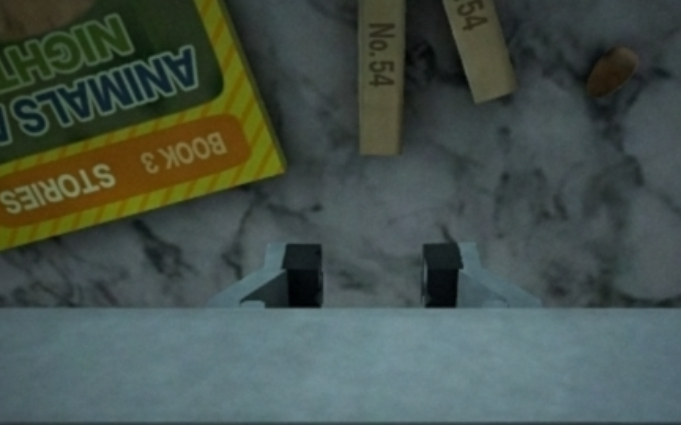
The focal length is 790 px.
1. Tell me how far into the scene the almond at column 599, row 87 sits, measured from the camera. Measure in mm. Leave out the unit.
287
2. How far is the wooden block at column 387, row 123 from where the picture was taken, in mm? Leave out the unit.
277
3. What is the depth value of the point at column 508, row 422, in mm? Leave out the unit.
135
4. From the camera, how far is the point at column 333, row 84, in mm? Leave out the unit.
298
